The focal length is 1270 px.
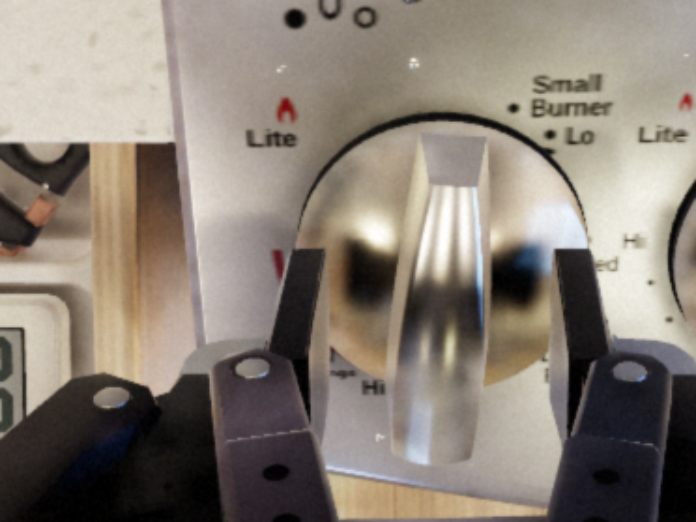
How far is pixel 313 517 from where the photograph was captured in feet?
0.462

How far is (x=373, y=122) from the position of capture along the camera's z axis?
8.95 inches

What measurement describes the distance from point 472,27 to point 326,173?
0.119 feet

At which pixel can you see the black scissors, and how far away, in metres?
(12, 221), 0.375 metres

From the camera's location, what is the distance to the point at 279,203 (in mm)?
236

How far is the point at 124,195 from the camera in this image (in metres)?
0.325

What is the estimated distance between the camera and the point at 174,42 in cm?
22.3

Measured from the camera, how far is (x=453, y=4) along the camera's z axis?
0.216m

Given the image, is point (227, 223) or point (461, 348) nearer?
point (461, 348)

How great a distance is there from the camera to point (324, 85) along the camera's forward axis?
0.737 ft

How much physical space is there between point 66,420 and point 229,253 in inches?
3.06

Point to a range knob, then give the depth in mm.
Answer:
[464, 242], 199 mm

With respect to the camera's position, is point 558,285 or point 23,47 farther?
point 23,47

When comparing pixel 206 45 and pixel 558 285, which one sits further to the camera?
pixel 206 45

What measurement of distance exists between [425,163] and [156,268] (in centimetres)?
15.5

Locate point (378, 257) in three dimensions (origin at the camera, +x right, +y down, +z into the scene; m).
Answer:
(0.005, -0.001, 0.219)

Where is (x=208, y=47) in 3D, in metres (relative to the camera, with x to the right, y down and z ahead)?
(-0.024, -0.037, 0.223)

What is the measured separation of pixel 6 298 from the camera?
0.402 m
